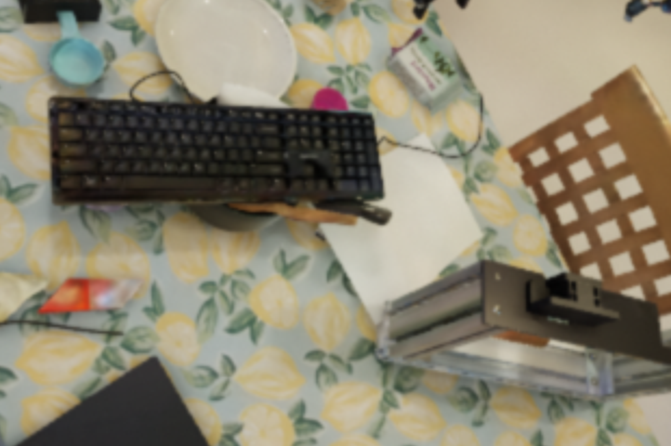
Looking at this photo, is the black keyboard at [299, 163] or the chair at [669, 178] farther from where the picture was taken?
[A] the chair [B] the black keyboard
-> [A] the chair
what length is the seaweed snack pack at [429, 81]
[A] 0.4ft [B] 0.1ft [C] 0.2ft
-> [A] 0.4ft
